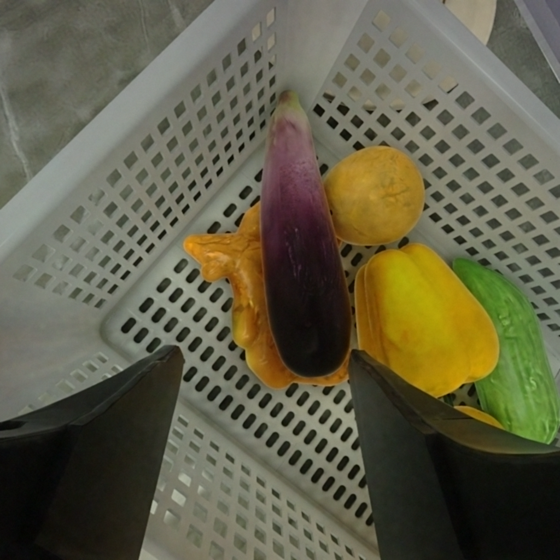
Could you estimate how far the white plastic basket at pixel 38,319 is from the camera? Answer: Seen from the camera, the white plastic basket at pixel 38,319 lies at a depth of 7.3 inches.
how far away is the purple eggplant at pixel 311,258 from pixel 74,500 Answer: Measured point to point, pixel 74,500 and the purple eggplant at pixel 311,258 are 5.9 inches apart.
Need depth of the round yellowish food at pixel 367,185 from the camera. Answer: The depth of the round yellowish food at pixel 367,185 is 8.7 inches.
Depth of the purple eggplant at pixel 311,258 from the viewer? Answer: Seen from the camera, the purple eggplant at pixel 311,258 lies at a depth of 8.0 inches.
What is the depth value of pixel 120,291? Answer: From the look of it, pixel 120,291 is 9.4 inches from the camera.
